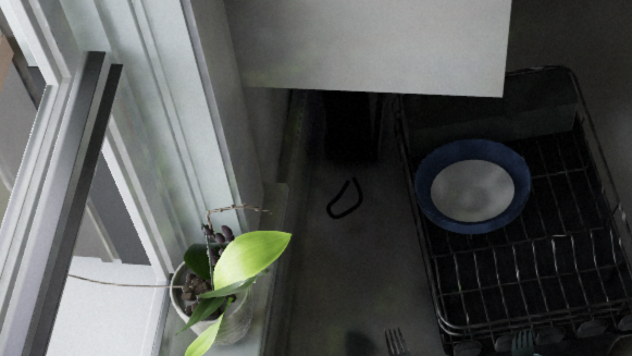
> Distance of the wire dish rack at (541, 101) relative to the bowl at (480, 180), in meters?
about 0.16 m
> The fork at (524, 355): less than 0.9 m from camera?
no
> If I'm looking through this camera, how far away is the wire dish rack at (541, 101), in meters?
about 1.66 m
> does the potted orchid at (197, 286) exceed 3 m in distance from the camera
no
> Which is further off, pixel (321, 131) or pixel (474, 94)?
pixel (321, 131)
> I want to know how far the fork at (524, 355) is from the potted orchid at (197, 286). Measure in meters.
about 0.48 m
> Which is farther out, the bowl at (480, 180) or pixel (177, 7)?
the bowl at (480, 180)
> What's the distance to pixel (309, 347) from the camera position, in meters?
about 1.63 m
